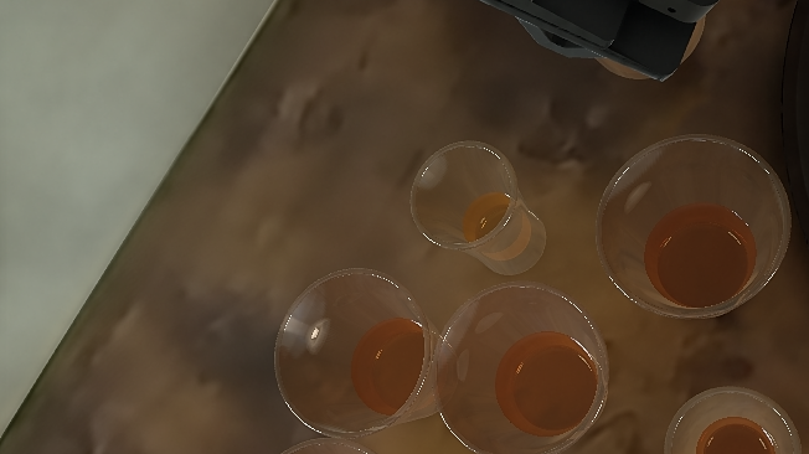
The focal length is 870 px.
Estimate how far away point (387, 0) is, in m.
0.453
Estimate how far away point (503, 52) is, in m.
0.427
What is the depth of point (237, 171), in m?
0.465
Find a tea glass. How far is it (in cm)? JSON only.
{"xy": [500, 387], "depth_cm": 37.2}
